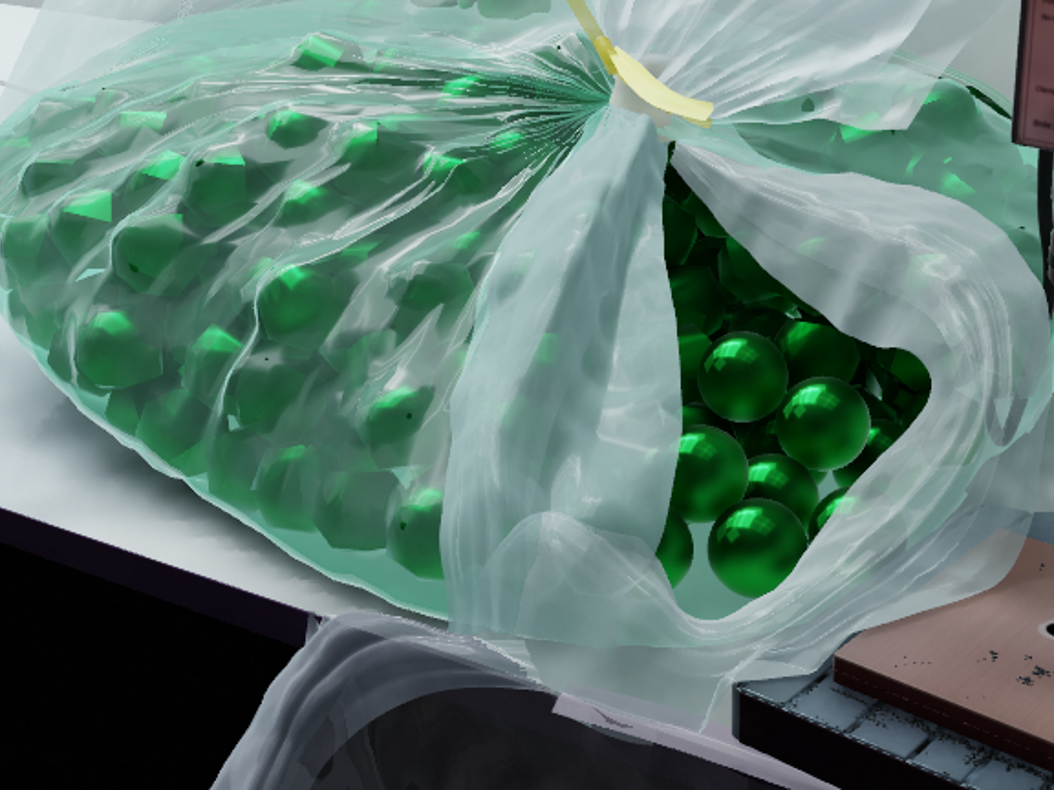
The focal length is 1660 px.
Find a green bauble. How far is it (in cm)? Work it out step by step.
Pixel: (837, 423)
Opposite edges: (776, 424), (871, 424)
Size in pixels = 871 − 776 = 95 px
Actual size ≈ 3.8 cm
Depth = focal length × actual size ÷ size in pixels = 1660 × 3.8 ÷ 95 = 66.4 cm
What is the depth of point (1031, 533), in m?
0.633
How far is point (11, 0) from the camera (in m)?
1.781
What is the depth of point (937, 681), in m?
0.520
